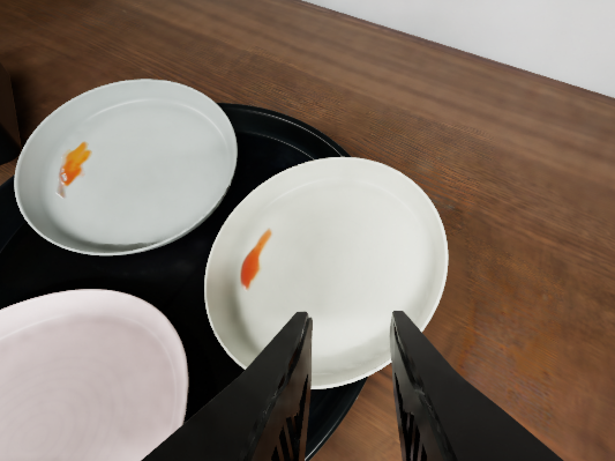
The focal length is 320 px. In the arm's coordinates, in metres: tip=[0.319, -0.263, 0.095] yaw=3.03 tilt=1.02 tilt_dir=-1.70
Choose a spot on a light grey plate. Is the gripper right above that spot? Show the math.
Light grey plate: at (119, 169)
Where the gripper would land: (351, 369)
Error right in the image ≈ -0.217 m
Error up in the image ≈ 0.180 m
Image right, in the arm's axes = (cos(yaw), sin(yaw)) = (cos(3.03), sin(3.03)) = (-0.994, 0.111)
Image up, in the arm's axes = (-sin(yaw), cos(yaw)) = (-0.111, -0.994)
Move = error right × image right + error up × image up = -0.217 × (-0.994, 0.111) + 0.180 × (-0.111, -0.994) = (0.196, -0.203) m
New position = tip + move = (0.319, -0.263) + (0.196, -0.203) = (0.515, -0.466) m
Distance to move = √(0.196² + (-0.203)²) = 0.282 m
Lined up (within 0.02 m)? 0.282 ≥ 0.02, so no
